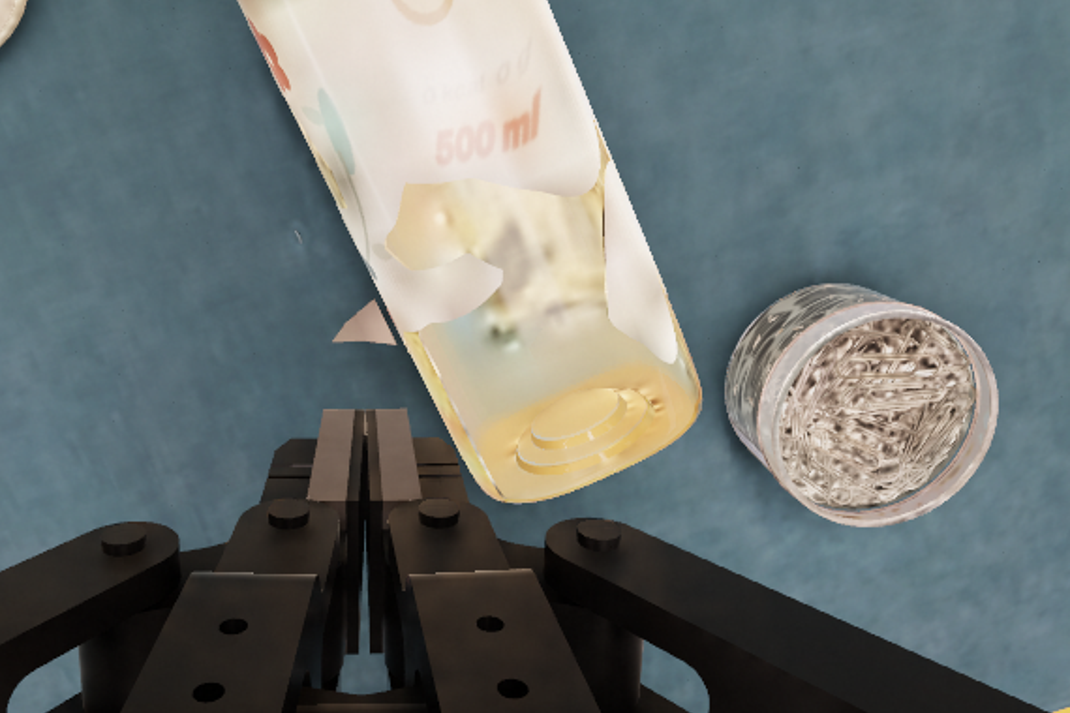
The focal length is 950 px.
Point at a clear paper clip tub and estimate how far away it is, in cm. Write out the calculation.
Location: (785, 344)
Edges: (807, 507), (908, 304)
Apparent size = √((908 − 807)² + (507 − 304)²) = 227 px
Actual size ≈ 5.8 cm
Depth = focal length × actual size / apparent size = 950 × 5.8 / 227 = 24.3 cm
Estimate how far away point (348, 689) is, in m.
0.295
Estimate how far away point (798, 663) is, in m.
0.086
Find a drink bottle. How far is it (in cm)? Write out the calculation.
Location: (451, 229)
Edges: (319, 166), (570, 59)
Apparent size = √((570 − 319)² + (166 − 59)²) = 273 px
Actual size ≈ 5.7 cm
Depth = focal length × actual size / apparent size = 950 × 5.7 / 273 = 19.8 cm
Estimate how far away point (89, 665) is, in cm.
10.5
